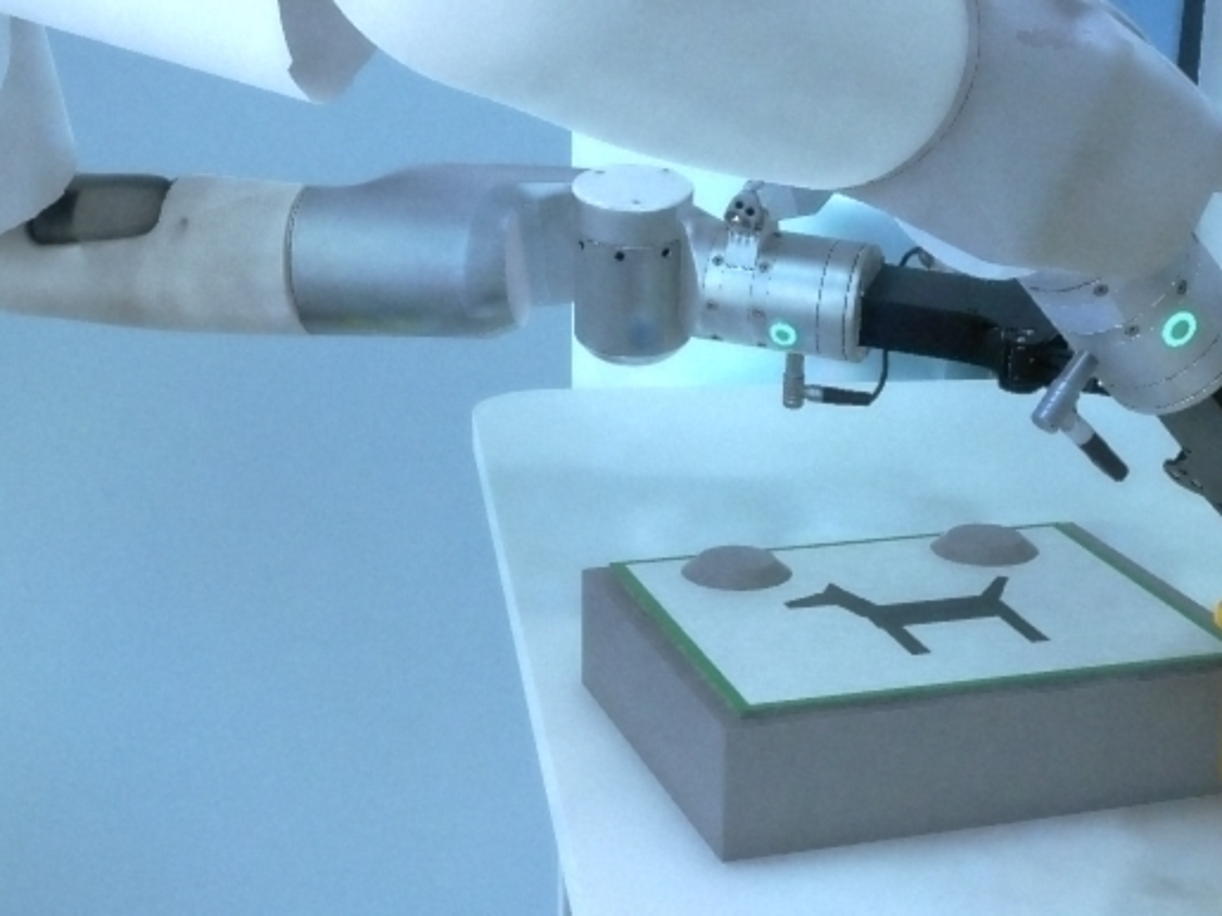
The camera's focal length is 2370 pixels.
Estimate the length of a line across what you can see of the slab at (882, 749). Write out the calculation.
Physical size ≈ 25.4 cm
Edges: (600, 705), (1193, 798)
Apparent size = sqrt((1193 - 600)^2 + (798 - 705)^2) = 600 px
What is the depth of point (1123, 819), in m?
0.96
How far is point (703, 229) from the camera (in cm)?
112.7
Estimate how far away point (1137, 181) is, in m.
0.70
